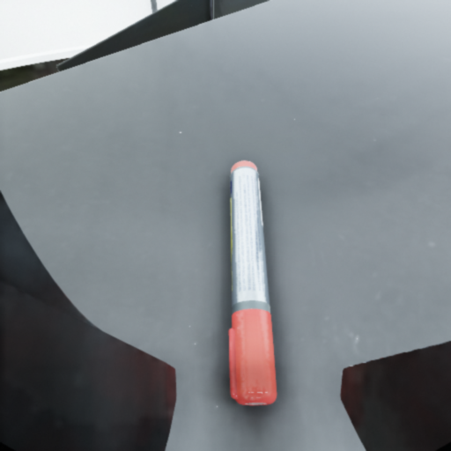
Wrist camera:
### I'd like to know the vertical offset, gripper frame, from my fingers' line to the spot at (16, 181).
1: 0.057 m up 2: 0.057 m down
1: 0.057 m up

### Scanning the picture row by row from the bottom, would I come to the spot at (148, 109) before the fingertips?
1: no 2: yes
1: no

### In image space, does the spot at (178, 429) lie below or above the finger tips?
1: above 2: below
2: below

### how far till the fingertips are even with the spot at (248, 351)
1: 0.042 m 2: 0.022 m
2: 0.022 m

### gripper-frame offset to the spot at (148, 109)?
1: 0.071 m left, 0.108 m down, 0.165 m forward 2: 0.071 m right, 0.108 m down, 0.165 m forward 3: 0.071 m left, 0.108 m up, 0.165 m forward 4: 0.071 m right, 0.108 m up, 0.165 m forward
3: 0.071 m left, 0.108 m up, 0.165 m forward

